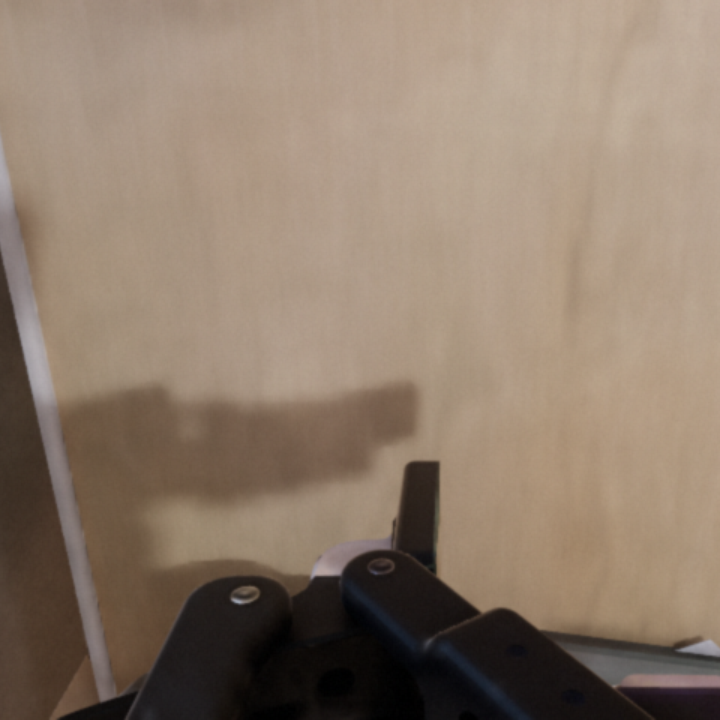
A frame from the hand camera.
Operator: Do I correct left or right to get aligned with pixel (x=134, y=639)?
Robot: left
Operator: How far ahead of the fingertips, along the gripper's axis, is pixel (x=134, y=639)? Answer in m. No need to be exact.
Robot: 0.12
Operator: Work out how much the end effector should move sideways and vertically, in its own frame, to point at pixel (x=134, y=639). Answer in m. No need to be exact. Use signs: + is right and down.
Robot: (-0.17, 0.13)
